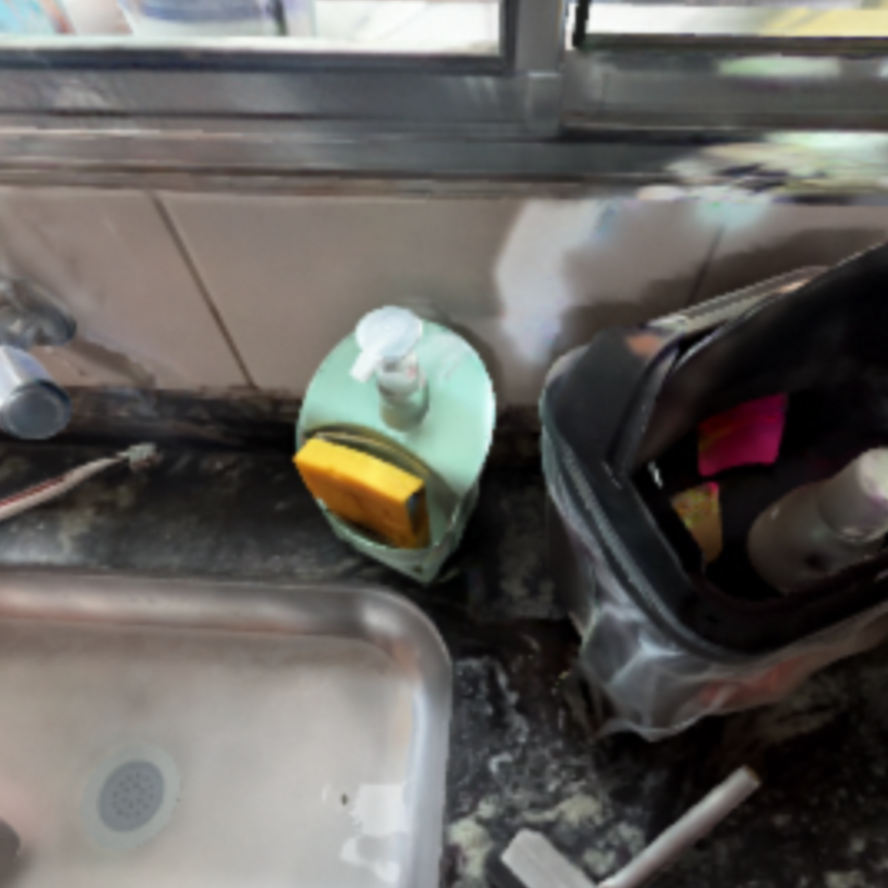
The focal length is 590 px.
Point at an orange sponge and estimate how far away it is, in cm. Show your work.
Pixel: (354, 497)
Edge pixels: (296, 466), (432, 534)
Span in pixels = √((432 - 296)² + (534 - 466)²) = 152 px
Actual span ≈ 9.5 cm
Depth = focal length · actual span / span in pixels = 590 · 9.5 / 152 = 36.9 cm
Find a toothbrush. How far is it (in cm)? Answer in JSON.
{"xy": [144, 457], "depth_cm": 48.8}
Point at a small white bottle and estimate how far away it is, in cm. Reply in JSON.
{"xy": [849, 513], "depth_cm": 25.2}
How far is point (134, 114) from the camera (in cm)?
29.4
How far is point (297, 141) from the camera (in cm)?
29.6
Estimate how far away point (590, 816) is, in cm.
37.8
